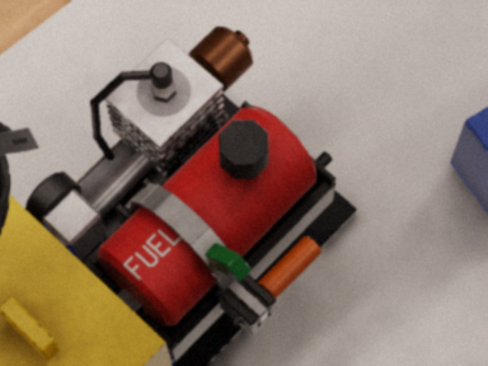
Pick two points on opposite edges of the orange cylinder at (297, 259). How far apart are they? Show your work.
Actual size ~ 4.2 cm
Endpoints: (266, 291), (314, 242)
Size in the image = sqrt((314 - 266)**2 + (291 - 242)**2) = 69 px
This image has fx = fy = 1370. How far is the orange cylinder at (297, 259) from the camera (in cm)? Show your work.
Distance from the camera = focal length * actual size / size in the image = 1370 * 4.2 / 69 = 83.4 cm
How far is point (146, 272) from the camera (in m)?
0.78
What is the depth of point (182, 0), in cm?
101.5
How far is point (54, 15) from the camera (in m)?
1.02
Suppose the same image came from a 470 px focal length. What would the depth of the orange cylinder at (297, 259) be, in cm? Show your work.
Distance from the camera = focal length * actual size / size in the image = 470 * 4.2 / 69 = 28.6 cm
